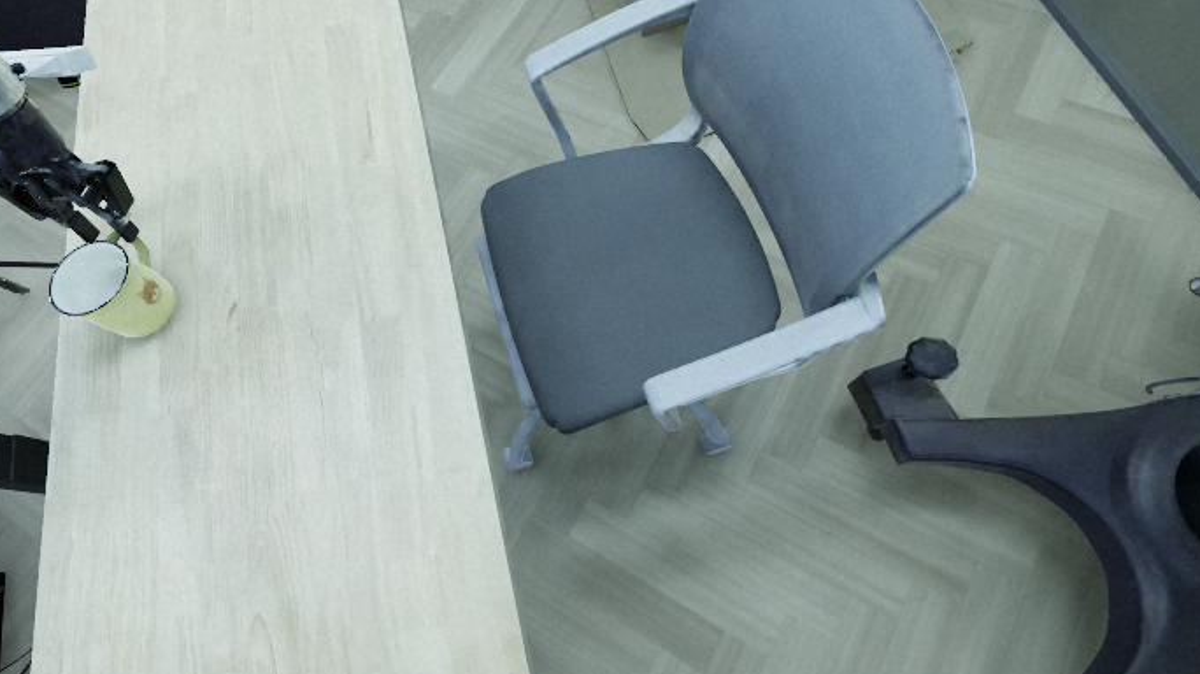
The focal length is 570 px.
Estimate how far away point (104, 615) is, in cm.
60.5
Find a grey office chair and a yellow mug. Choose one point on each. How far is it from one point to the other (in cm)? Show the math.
Grey office chair: pixel (642, 246), depth ≈ 94.4 cm
Yellow mug: pixel (99, 297), depth ≈ 70.6 cm
Offset in the image plane ≈ 72.2 cm
Depth offset = 94.4 - 70.6 = 23.8 cm
Total distance = sqrt(offset in the image plane^2 + depth offset^2) = sqrt(72.2^2 + 23.8^2) = 76.0 cm
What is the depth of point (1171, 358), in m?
1.22
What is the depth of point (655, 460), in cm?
127.6
